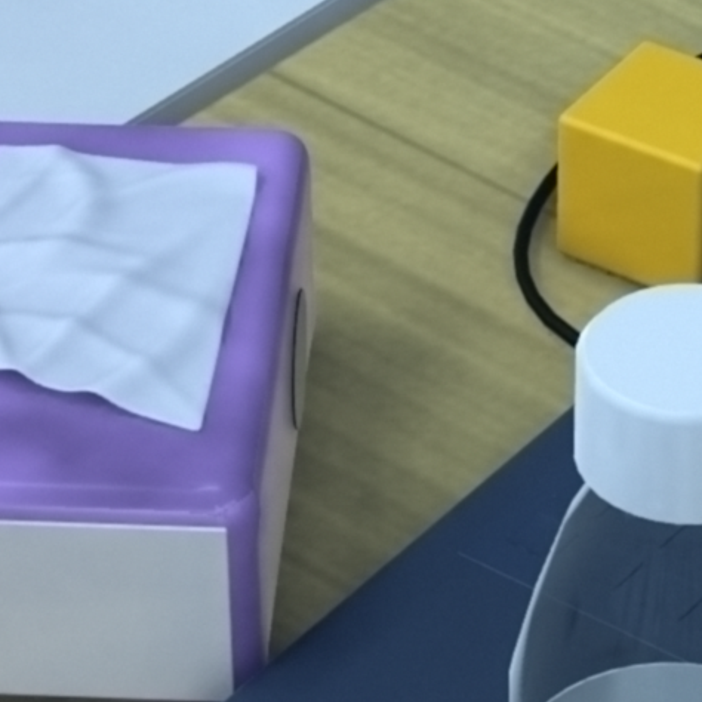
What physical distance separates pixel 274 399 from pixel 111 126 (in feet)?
0.352

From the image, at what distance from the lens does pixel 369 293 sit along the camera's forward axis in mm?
1161

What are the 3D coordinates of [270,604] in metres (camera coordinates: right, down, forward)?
(-0.018, 0.058, 1.044)

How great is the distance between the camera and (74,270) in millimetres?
1053

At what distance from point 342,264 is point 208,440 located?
0.166 metres

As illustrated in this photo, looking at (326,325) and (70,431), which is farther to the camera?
(326,325)

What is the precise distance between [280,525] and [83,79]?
21.5cm

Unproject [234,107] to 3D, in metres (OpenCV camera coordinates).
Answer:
(-0.031, -0.065, 1.229)

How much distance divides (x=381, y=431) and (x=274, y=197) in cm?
6.8

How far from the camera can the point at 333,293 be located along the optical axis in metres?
1.162

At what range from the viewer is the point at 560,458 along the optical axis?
108.1cm

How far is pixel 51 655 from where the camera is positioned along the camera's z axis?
102.4cm

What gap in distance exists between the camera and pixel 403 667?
1022 millimetres

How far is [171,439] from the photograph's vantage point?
1.015 m

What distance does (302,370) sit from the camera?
109.7cm

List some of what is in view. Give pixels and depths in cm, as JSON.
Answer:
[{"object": "tissue", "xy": [148, 264], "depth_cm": 105.7}, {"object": "bottle", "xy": [698, 674], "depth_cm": 78.4}]
